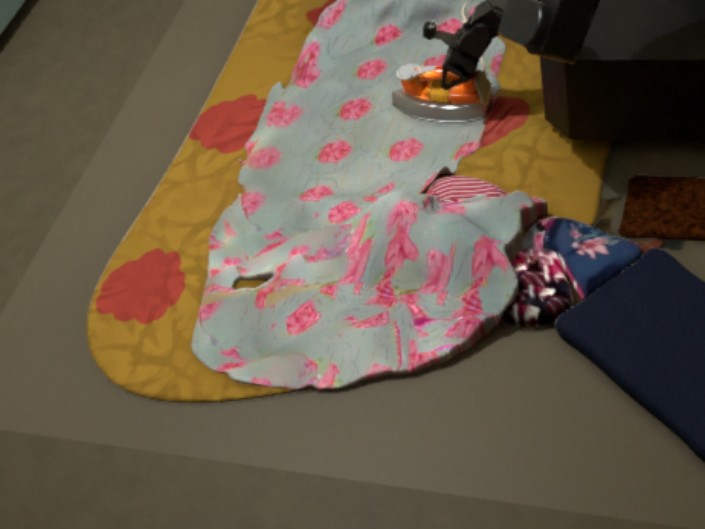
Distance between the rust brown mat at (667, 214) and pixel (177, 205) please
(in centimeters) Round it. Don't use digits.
One hundred seven centimetres
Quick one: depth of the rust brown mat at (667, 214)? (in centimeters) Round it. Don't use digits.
One hundred ninety-six centimetres
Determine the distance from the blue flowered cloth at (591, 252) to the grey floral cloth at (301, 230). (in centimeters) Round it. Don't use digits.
Sixty centimetres
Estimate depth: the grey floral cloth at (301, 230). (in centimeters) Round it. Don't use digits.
Two hundred ten centimetres
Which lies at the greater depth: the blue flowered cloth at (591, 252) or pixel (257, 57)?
Pixel (257, 57)
